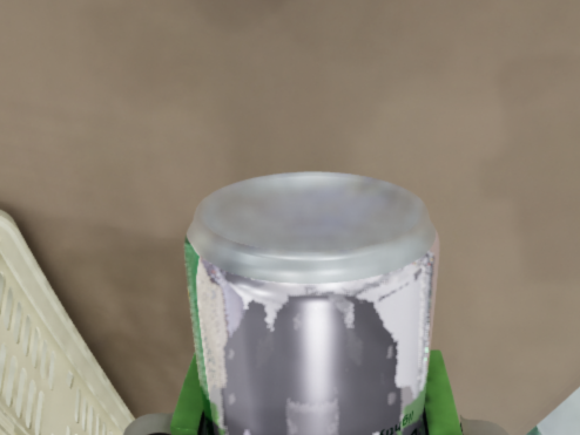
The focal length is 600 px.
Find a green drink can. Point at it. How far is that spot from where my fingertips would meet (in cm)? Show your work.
Where the fingertips would meet: pixel (315, 376), depth ≈ 16.7 cm
Green drink can: pixel (281, 291), depth ≈ 10.0 cm
Ahead = object depth - fingertip depth = 10.0 - 16.7 = -6.7 cm
Right of the fingertips ≈ -0.4 cm
Down from the fingertips ≈ -3.2 cm
Straight-line distance = sqrt(ahead^2 + right^2 + down^2) = sqrt((-6.7)^2 + (-0.4)^2 + (-3.2)^2) = 7.4 cm
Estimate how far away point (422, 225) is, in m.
0.113
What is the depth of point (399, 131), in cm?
25.8
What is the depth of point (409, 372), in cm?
11.6
